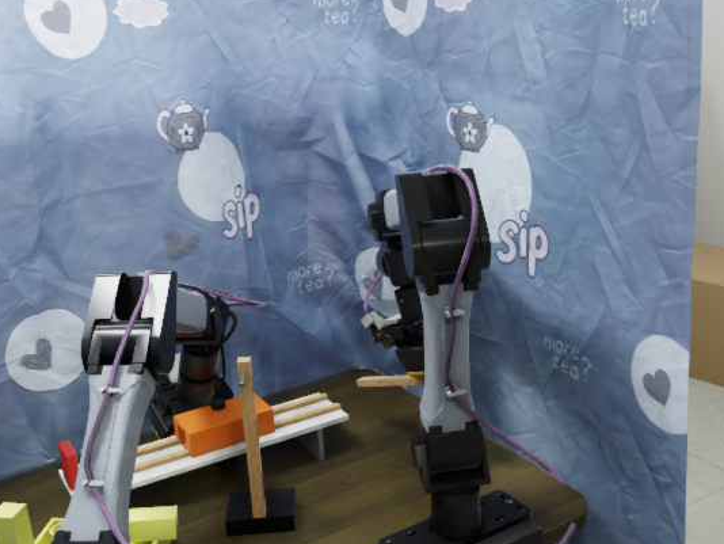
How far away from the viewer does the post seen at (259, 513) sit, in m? about 1.21 m
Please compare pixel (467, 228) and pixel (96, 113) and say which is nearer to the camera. pixel (467, 228)
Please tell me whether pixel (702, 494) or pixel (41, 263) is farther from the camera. pixel (702, 494)
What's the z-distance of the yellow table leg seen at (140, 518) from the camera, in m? about 1.17 m
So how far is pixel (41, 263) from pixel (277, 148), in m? about 0.42 m
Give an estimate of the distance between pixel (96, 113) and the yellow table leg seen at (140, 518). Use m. about 0.57 m
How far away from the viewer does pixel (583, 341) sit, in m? about 1.22 m
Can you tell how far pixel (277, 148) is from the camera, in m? about 1.52 m
